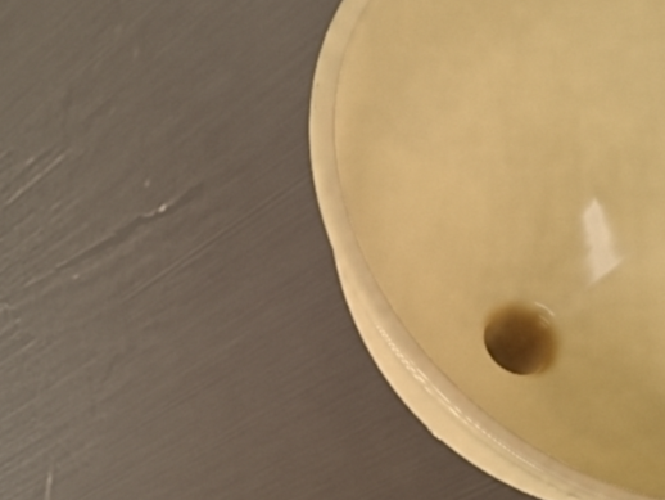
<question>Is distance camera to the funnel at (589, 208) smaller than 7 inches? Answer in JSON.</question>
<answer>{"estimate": false}</answer>
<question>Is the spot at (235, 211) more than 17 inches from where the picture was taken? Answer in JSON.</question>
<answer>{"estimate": false}</answer>
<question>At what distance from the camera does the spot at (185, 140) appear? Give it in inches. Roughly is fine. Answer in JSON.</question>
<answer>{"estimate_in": 12}</answer>
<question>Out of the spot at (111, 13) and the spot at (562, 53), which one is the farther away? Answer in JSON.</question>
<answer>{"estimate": "spot at (111, 13)"}</answer>
